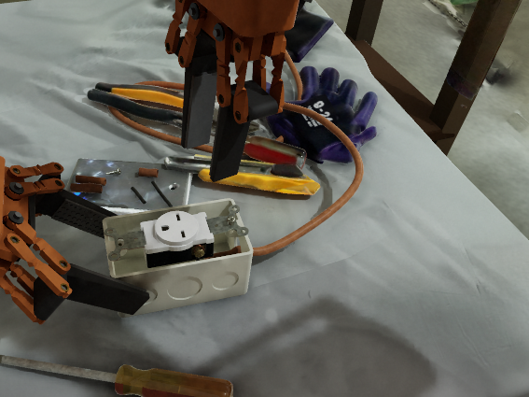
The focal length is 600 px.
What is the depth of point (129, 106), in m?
0.627
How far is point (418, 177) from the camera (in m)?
0.580
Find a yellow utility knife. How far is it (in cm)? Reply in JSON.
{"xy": [251, 174], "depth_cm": 55.3}
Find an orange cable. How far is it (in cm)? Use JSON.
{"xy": [308, 226], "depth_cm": 48.5}
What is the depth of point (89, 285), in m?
0.392
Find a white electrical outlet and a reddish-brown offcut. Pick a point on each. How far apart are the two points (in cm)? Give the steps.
White electrical outlet: at (168, 240), depth ≈ 42.8 cm
Reddish-brown offcut: at (83, 187), depth ≈ 53.4 cm
Offset across the image ≈ 9.4 cm
Depth offset = 53.4 - 42.8 = 10.6 cm
Total distance = √(offset across the image² + depth offset²) = √(9.4² + 10.6²) = 14.2 cm
